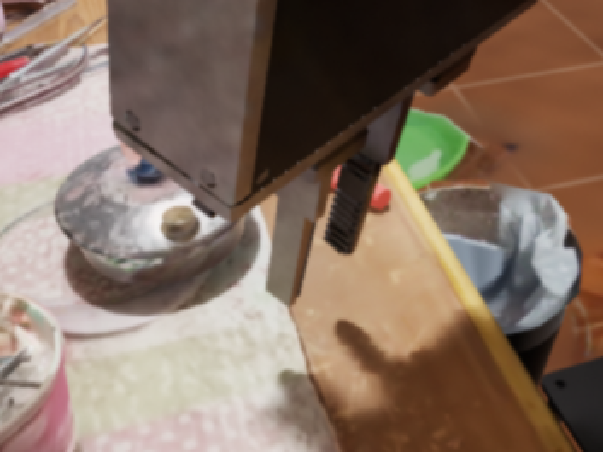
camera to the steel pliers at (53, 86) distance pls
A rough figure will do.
~52 cm

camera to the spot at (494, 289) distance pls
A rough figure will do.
~120 cm

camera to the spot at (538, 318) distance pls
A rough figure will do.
~102 cm

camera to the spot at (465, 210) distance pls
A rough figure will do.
~122 cm

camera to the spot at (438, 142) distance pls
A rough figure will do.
~164 cm

